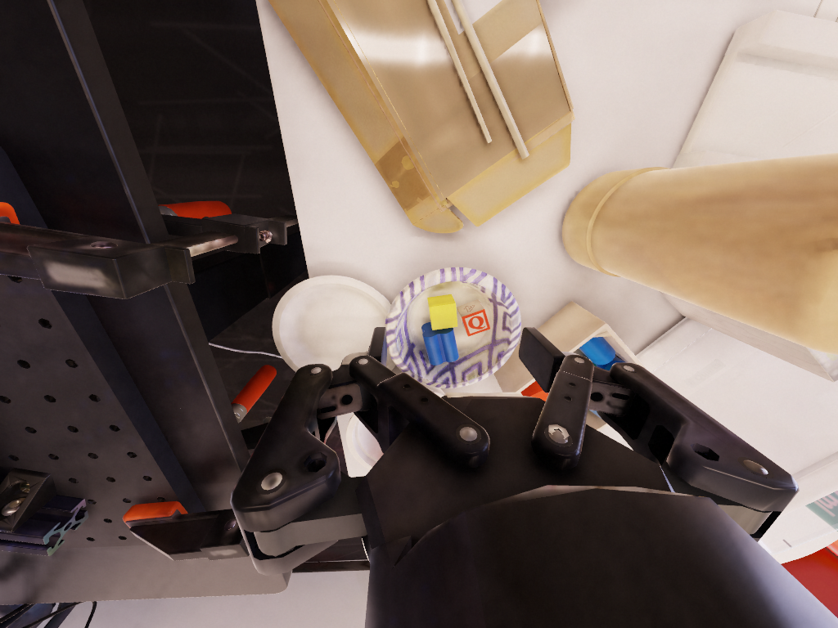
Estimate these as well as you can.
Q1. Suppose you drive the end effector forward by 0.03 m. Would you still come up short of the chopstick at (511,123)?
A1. Yep

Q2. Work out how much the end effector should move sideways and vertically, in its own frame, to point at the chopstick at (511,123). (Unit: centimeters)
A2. Right: 5.3 cm, then up: 13.5 cm

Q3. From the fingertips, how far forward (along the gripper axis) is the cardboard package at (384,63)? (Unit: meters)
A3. 0.081 m

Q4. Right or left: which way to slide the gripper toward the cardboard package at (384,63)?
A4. Left

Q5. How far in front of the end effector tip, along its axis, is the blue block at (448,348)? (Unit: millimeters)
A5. 103 mm

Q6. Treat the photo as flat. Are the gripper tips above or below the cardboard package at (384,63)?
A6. Below

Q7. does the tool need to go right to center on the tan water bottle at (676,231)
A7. Yep

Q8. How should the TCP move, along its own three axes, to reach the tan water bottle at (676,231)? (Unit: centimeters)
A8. Right: 13.9 cm, then up: 6.2 cm, then forward: 0.7 cm

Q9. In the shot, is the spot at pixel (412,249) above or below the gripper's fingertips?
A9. Above

